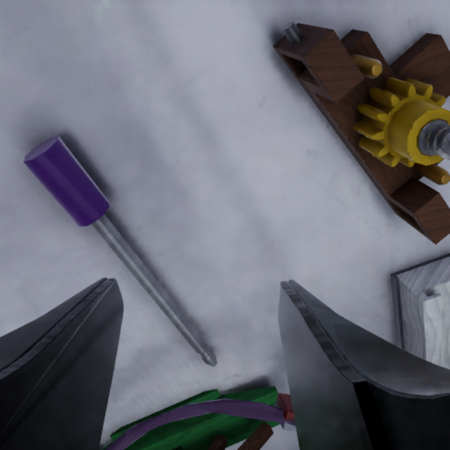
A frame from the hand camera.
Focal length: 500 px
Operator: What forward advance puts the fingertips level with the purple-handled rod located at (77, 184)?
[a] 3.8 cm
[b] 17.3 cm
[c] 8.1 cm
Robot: [c]
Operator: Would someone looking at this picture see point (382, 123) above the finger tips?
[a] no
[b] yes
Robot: [b]
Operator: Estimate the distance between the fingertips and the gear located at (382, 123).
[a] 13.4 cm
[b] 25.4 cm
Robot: [a]
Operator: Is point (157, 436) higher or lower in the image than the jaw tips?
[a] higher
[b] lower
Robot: [b]
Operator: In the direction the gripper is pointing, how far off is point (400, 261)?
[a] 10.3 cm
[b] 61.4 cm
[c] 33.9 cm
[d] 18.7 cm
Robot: [a]
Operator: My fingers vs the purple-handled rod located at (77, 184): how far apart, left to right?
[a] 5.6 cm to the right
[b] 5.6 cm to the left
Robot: [b]
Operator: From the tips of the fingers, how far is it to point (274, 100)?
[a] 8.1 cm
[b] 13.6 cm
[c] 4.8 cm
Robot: [b]
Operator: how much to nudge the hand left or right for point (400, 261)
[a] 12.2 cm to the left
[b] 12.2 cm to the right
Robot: [b]
